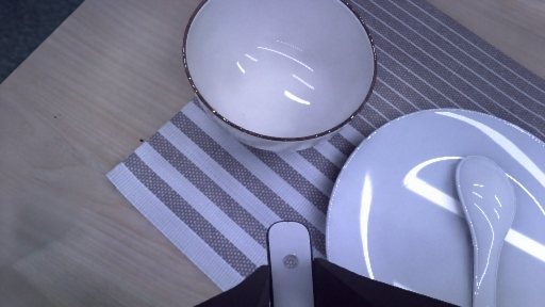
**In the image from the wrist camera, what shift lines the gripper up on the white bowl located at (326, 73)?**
Right 0.034 metres and up 0.078 metres

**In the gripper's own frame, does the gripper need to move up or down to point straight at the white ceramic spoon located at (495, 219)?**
Down

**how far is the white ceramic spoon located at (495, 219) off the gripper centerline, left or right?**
Right 0.138 metres

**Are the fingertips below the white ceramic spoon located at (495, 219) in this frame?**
Yes

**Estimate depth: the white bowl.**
0.243 metres

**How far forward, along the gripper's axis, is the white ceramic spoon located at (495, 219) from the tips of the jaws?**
0.094 metres

